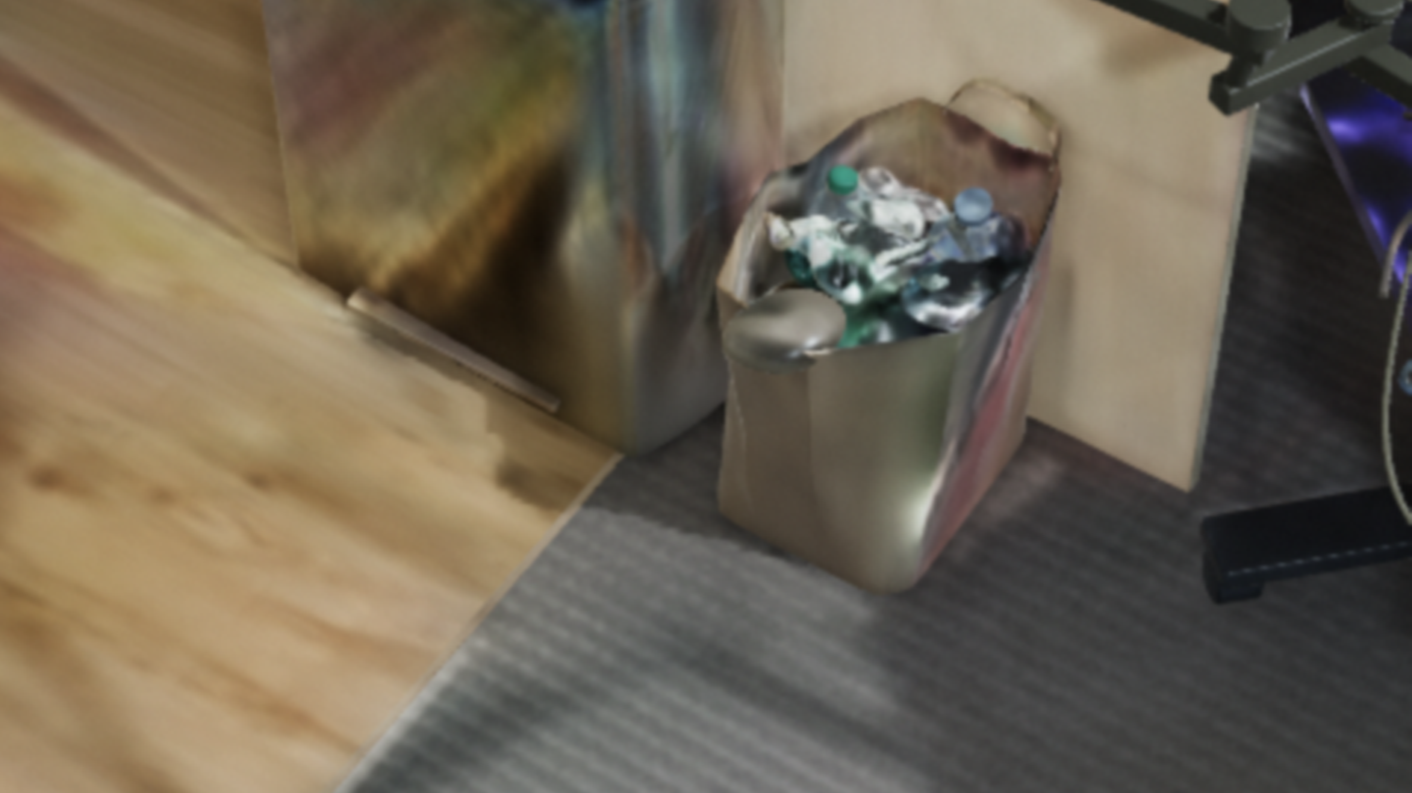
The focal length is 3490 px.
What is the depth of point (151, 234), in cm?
367.2
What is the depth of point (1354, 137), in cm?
266.1
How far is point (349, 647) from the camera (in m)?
3.28
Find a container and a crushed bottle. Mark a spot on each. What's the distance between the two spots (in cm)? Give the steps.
Container: pixel (794, 322), depth ≈ 301.9 cm
Crushed bottle: pixel (1003, 237), depth ≈ 316.2 cm
Gap in the image plane ≈ 21.4 cm
Depth gap = 316.2 − 301.9 = 14.3 cm
Total distance = √(gap in the image plane² + depth gap²) = √(21.4² + 14.3²) = 25.7 cm
